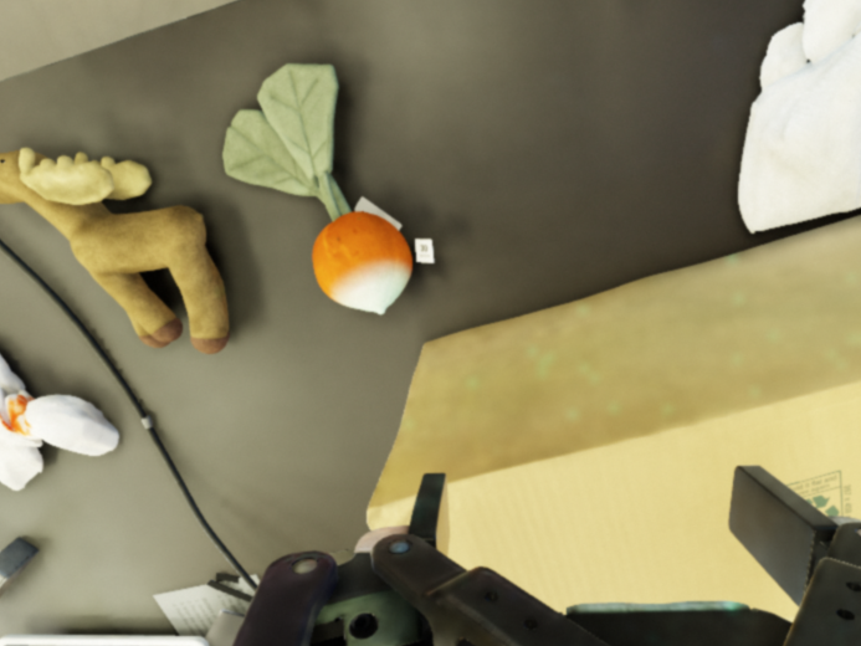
Q: Is the gripper to the left of the surface at (765, 280) in the image?
(A) Yes
(B) No
A: (A)
Q: How far does the hand have to reach forward to get level with the surface at (765, 280)?
(A) 11.9 cm
(B) 25.2 cm
(C) 5.7 cm
A: (B)
Q: In camera terms, does the TCP go up or down to point at the surface at (765, 280)?
(A) down
(B) up
A: (B)
